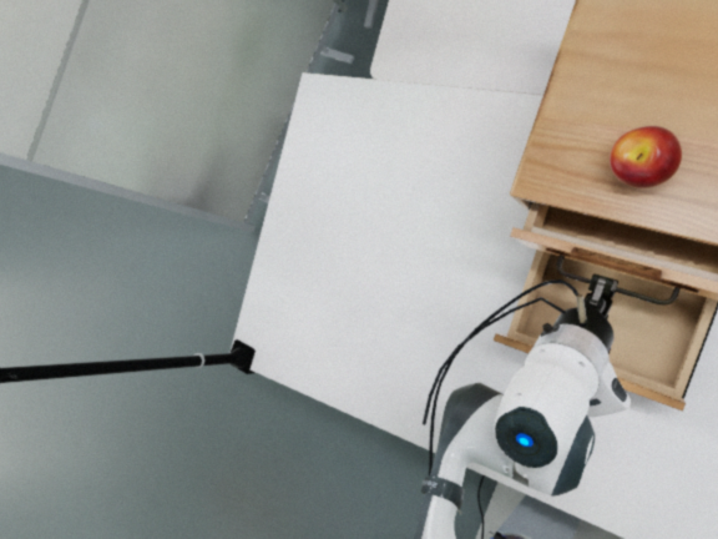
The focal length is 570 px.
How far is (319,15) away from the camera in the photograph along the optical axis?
7.315 feet

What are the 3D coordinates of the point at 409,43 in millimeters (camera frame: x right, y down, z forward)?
(119, -540, 1377)

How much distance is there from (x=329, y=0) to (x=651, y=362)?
71.62 inches

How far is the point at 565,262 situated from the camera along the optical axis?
43.98 inches

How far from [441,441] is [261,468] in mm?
1803

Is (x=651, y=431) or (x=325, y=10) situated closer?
(x=651, y=431)

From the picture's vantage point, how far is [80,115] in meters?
1.591

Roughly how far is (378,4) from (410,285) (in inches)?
57.85

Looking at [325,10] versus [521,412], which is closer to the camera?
[521,412]

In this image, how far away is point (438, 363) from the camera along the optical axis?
4.194ft

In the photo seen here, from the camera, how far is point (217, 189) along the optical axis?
2176 millimetres

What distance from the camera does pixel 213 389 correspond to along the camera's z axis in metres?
2.516

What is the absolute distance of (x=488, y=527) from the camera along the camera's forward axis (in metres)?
1.926

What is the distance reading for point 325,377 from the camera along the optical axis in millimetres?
1402

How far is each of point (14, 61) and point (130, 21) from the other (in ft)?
1.158

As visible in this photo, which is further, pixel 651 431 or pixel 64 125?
pixel 64 125

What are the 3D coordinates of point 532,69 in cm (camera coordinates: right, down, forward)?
(36.6, -42.4, 124.1)
